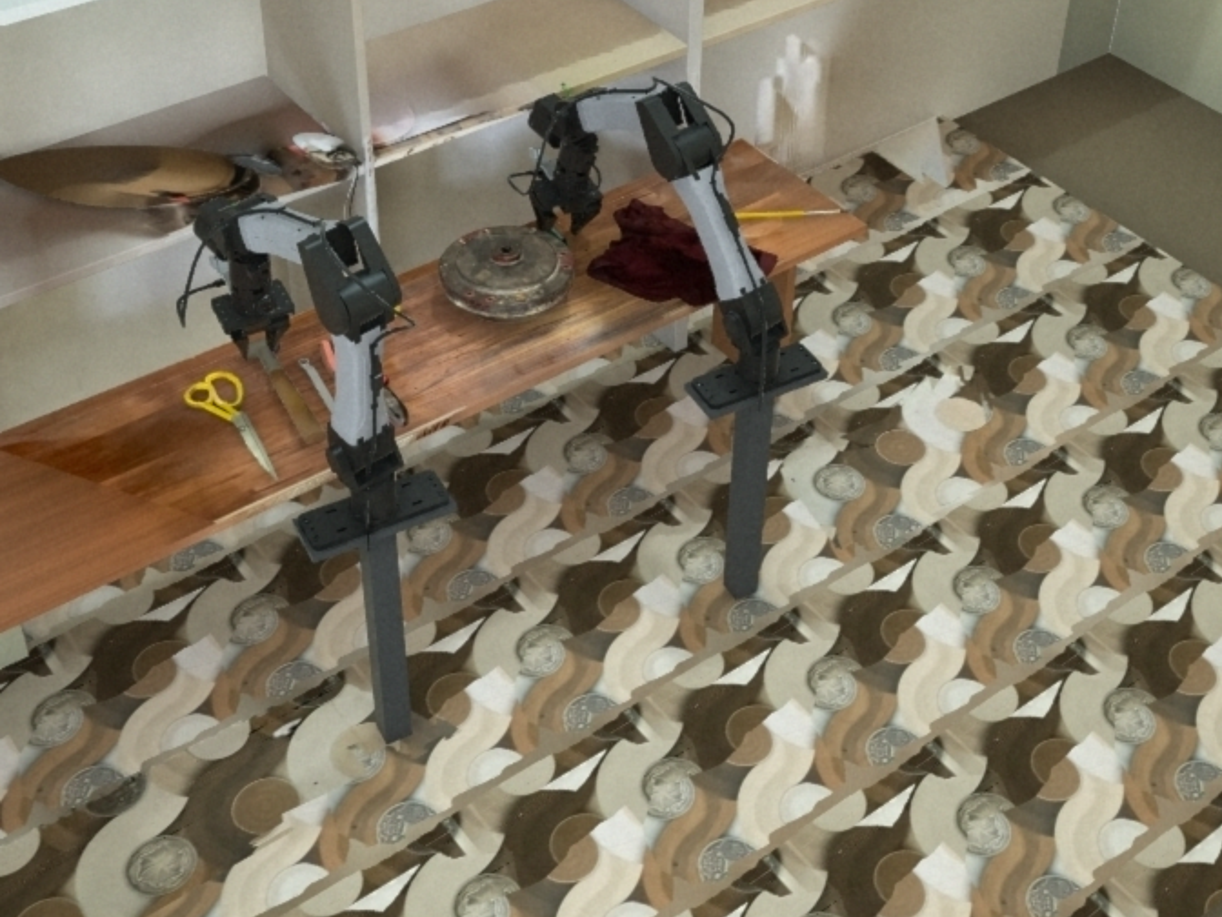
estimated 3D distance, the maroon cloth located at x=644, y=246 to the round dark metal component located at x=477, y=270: 32 cm
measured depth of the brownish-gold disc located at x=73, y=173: 271 cm
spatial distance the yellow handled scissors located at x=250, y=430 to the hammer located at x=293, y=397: 8 cm
